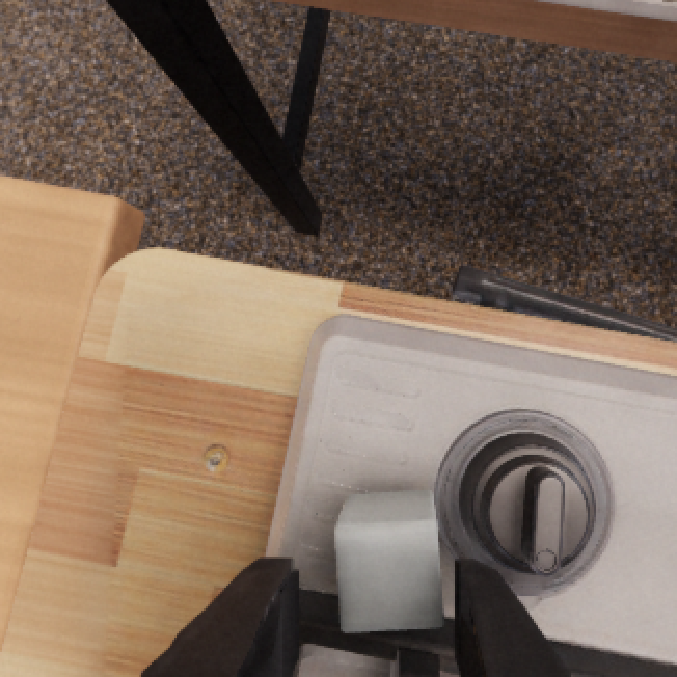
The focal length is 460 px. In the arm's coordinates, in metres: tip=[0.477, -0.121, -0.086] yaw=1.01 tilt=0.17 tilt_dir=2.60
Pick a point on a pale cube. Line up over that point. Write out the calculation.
Pale cube: pixel (381, 543)
Spot straight below the gripper: (376, 601)
Gap right in the image ≈ 0.001 m
Gap up in the image ≈ 0.013 m
Image right, in the arm's axes = (cos(yaw), sin(yaw)) = (cos(1.01), sin(1.01)) = (0.532, 0.847)
Image up, in the arm's axes = (-sin(yaw), cos(yaw)) = (-0.847, 0.532)
Move = gap right · image right + gap up · image up = 0.001 · (0.532, 0.847) + 0.013 · (-0.847, 0.532) = (-0.010, 0.008) m
New position = tip + move = (0.477, -0.121) + (-0.010, 0.008) = (0.467, -0.113) m
Distance to move = √((-0.010)² + 0.008²) = 0.013 m
Lined up before moving (within 0.02 m)? 0.013 < 0.02, so yes
